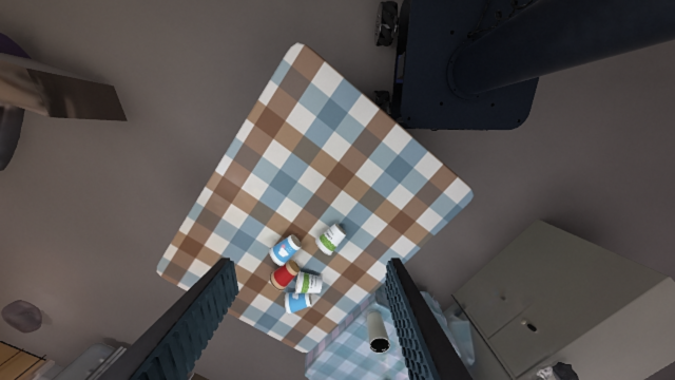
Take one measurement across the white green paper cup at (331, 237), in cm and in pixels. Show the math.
True size ≈ 9.3 cm
Endpoints: (320, 249), (341, 228)
Size in pixels = √((341 − 320)² + (249 − 228)²) = 30 px
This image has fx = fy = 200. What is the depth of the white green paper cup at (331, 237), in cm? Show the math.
Distance = focal length × true size ÷ size in pixels = 200 × 9.3 ÷ 30 = 62.0 cm
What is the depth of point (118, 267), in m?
1.22
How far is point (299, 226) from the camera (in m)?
0.67
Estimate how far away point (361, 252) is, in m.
0.70
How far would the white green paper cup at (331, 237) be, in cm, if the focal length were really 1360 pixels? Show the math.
Distance = focal length × true size ÷ size in pixels = 1360 × 9.3 ÷ 30 = 421.6 cm
